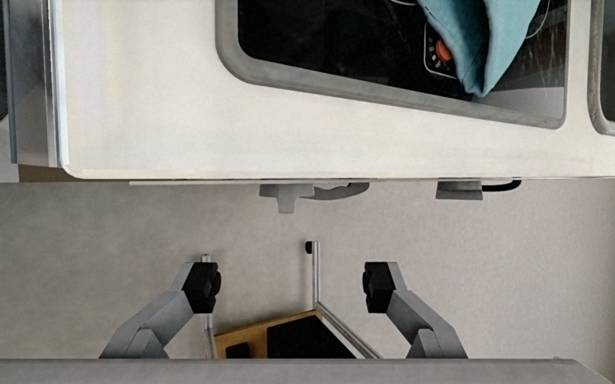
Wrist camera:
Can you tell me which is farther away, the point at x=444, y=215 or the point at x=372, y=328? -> Comparing the point at x=444, y=215 with the point at x=372, y=328, the object at greater depth is the point at x=444, y=215.
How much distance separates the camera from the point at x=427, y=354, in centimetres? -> Seen from the camera, the point at x=427, y=354 lies at a depth of 8.6cm.
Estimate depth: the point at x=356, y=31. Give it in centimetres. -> The range from the camera to the point at x=356, y=31 is 12.1cm.
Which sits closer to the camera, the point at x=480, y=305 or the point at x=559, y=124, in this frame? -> Of the two, the point at x=480, y=305 and the point at x=559, y=124, the one nearest the camera is the point at x=559, y=124.
